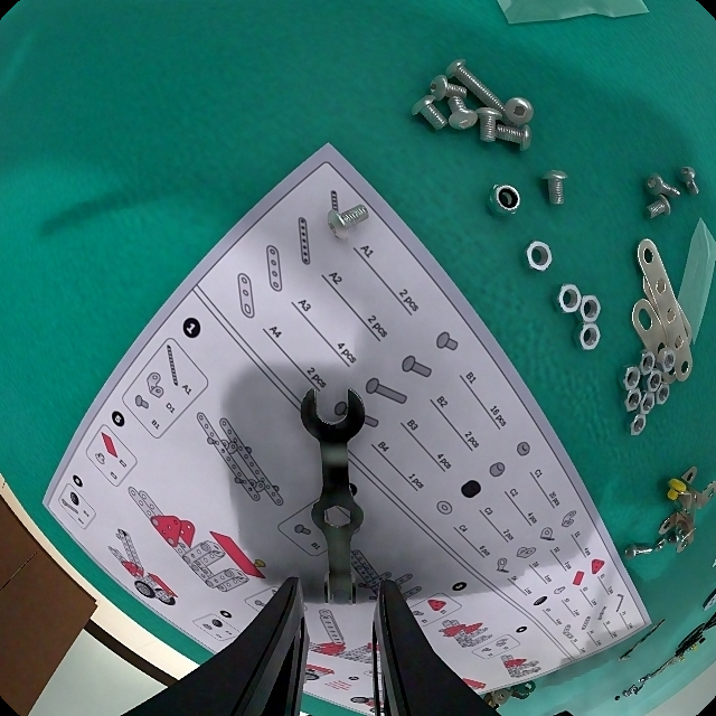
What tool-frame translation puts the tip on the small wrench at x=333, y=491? 0.000 m to the left, 0.035 m up, 0.006 m forward
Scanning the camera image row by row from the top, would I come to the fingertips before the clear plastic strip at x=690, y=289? no
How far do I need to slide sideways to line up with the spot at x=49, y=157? 0.091 m to the left
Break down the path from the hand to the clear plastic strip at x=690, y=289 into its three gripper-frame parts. 0.107 m to the right, 0.091 m up, 0.006 m forward
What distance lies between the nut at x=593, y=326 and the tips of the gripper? 0.100 m
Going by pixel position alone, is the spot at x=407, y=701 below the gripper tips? yes
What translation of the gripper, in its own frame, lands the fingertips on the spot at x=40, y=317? 0.093 m to the left, 0.081 m up, 0.010 m forward
